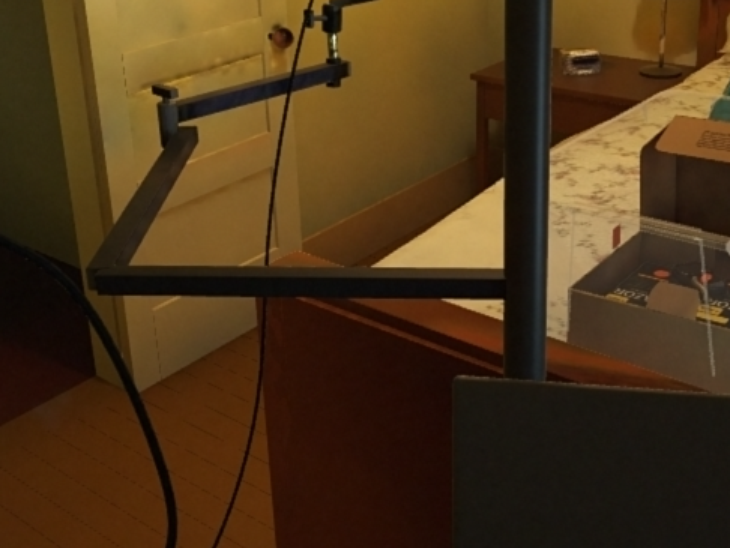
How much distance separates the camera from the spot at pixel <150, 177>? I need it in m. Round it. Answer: It's roughly 1.0 m from the lens.
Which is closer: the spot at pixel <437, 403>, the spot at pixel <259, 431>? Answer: The spot at pixel <437, 403>, by the look of it.
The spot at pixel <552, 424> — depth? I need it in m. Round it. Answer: Around 0.5 m.
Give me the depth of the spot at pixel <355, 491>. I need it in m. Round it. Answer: It's roughly 1.5 m from the lens.
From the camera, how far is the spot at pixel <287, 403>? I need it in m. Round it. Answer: Looks like 1.6 m.
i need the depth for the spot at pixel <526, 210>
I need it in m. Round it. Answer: Looks like 0.8 m.
